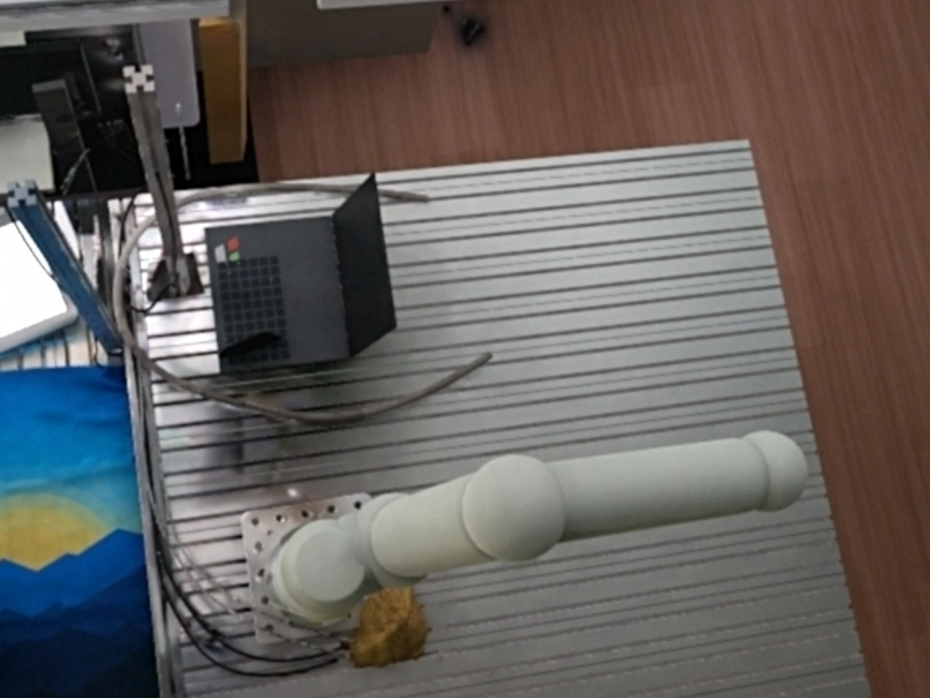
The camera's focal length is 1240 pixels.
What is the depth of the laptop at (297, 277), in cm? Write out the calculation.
Real size ≈ 26.6 cm
Opposite edges: (289, 218), (310, 364)
Apparent size = sqrt((310 - 289)^2 + (364 - 218)^2) = 148 px
Depth = focal length * real size / apparent size = 1240 * 26.6 / 148 = 222.9 cm
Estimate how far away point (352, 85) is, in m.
3.21
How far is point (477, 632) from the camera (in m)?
2.10
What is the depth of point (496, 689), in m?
2.08
